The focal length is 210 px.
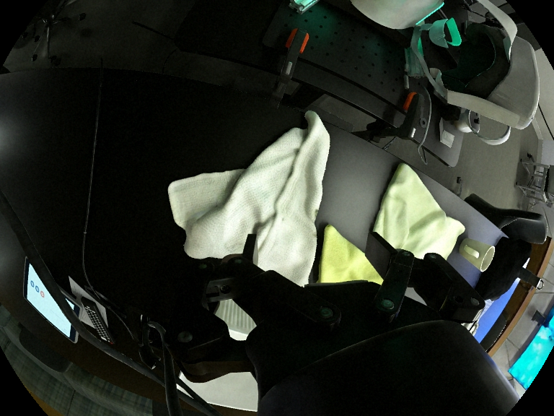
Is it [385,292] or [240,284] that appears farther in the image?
[240,284]

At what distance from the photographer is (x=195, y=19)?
0.784 ft

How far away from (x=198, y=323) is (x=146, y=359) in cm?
7.9

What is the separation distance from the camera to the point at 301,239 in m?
0.402

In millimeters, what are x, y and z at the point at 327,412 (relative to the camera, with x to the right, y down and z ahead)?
(9, 37, 25)

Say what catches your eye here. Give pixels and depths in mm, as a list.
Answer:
- mug (477, 258): 408 mm

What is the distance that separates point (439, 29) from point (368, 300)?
36.9cm

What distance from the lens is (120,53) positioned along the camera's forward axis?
2.524 ft

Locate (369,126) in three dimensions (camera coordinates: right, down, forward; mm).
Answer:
(194, -170, 396)

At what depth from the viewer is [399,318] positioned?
0.224 feet

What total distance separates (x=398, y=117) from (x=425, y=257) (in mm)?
319

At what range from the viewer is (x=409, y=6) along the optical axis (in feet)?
0.519

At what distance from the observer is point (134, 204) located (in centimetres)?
35.9

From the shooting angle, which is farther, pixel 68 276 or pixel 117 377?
pixel 117 377

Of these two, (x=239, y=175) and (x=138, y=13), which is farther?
(x=138, y=13)

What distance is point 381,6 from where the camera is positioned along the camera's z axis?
0.584ft

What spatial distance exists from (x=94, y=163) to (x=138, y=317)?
400 millimetres

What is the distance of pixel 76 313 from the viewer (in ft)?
1.173
